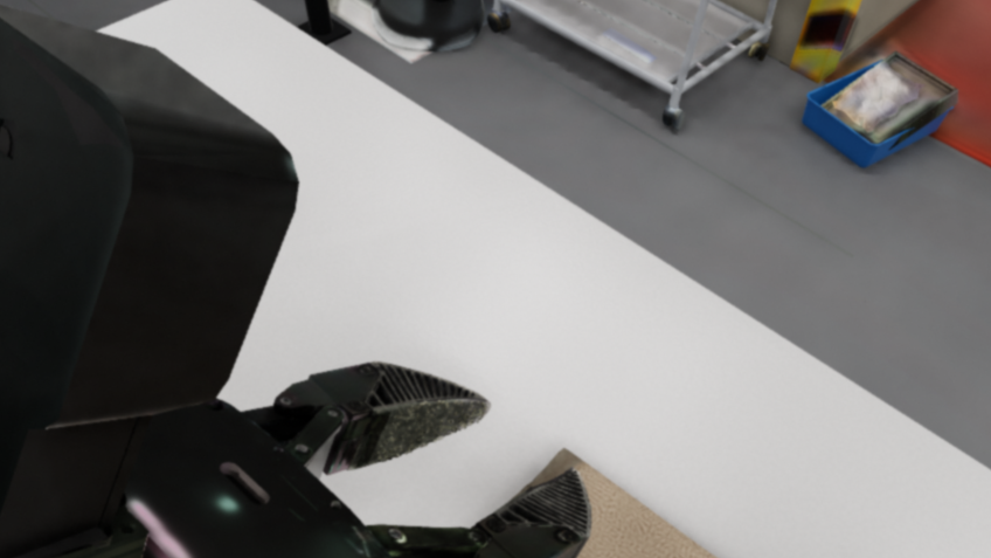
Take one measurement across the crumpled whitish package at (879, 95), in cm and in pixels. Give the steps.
Real size: about 14.1 cm
Edges: (852, 119), (902, 76)
Size in the image = sqrt((902 - 852)^2 + (119 - 76)^2) = 66 px
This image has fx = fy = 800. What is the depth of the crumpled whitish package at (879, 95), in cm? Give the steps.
Depth = focal length * real size / size in the image = 800 * 14.1 / 66 = 170.9 cm
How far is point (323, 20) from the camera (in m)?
1.888
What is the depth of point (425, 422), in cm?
30.8
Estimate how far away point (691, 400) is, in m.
0.411
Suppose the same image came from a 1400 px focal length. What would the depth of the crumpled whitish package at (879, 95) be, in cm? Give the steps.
Depth = focal length * real size / size in the image = 1400 * 14.1 / 66 = 299.1 cm
